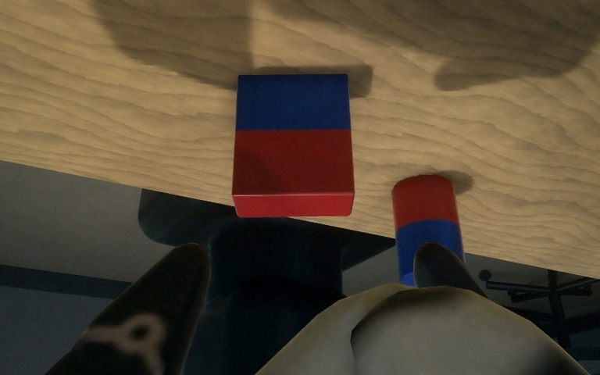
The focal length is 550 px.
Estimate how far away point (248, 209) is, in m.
0.12
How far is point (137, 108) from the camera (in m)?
0.14
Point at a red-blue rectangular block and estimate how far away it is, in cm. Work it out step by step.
Pixel: (316, 156)
Edge pixels: (292, 74), (293, 216)
Span in pixels = √((293 − 292)² + (216 − 74)²) = 142 px
Actual span ≈ 3.3 cm
Depth = focal length × actual span / span in pixels = 550 × 3.3 / 142 = 12.8 cm
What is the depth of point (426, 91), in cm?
13.5
